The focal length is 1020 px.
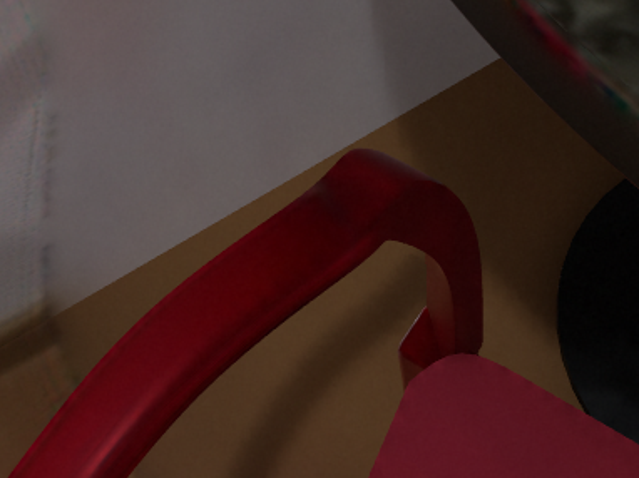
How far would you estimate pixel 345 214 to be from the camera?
347mm

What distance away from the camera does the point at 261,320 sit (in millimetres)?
335

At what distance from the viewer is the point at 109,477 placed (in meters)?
0.32

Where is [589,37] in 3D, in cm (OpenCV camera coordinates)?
(5.9, -4.4, 22.1)

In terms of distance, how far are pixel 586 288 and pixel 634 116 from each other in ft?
2.50

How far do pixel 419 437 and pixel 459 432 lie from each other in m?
0.02

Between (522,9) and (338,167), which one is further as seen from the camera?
(338,167)

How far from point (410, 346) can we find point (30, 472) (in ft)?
0.97

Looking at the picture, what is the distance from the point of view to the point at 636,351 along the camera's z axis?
913mm

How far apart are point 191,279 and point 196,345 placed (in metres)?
0.02

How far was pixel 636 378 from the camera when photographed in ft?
2.96

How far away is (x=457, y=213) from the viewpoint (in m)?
0.43

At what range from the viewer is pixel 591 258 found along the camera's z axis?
0.96m

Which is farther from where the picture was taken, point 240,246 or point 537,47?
point 240,246

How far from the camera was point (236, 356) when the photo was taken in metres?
0.34

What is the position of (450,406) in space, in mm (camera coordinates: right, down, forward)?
(66, 85, 522)
